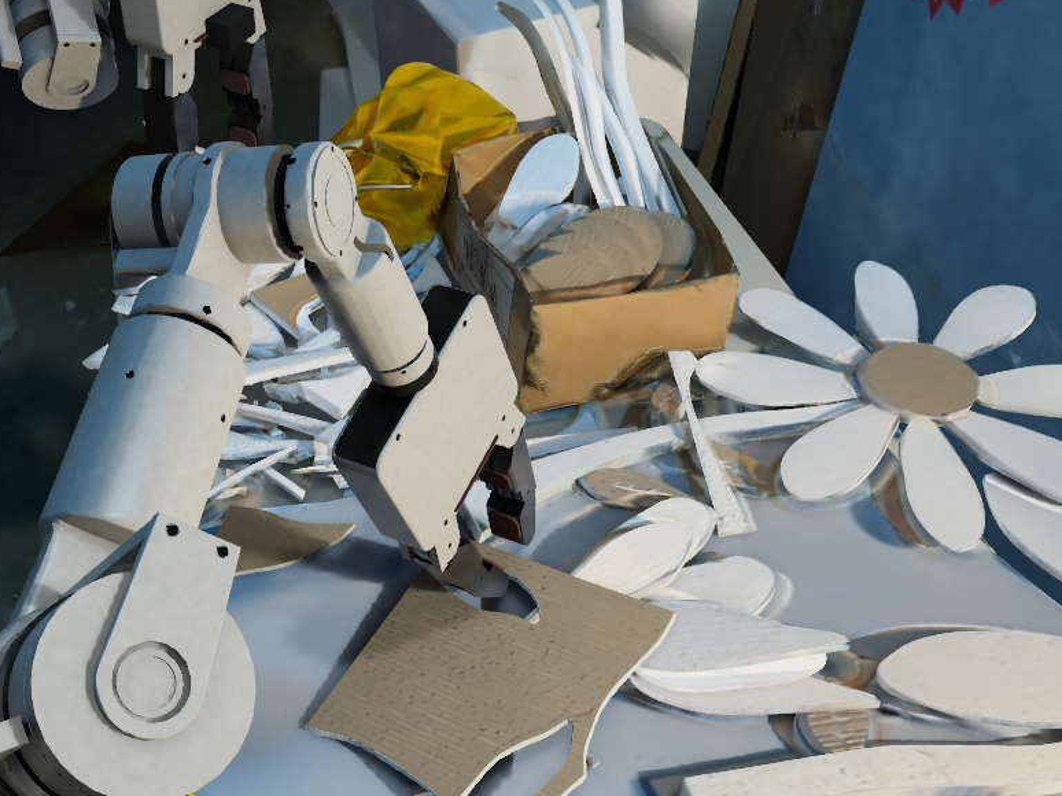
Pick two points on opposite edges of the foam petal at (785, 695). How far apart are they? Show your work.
Physical size ≈ 18.2 cm
Endpoints: (642, 692), (878, 697)
Size in pixels = √((878 − 642)² + (697 − 692)²) = 236 px
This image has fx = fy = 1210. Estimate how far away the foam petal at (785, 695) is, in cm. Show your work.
Distance from the camera = focal length × physical size / size in pixels = 1210 × 18.2 / 236 = 93.3 cm
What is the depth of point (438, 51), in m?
1.687
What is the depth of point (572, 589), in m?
1.015
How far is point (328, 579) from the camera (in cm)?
107.1
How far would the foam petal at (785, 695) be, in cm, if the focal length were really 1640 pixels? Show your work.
Distance from the camera = focal length × physical size / size in pixels = 1640 × 18.2 / 236 = 126.5 cm
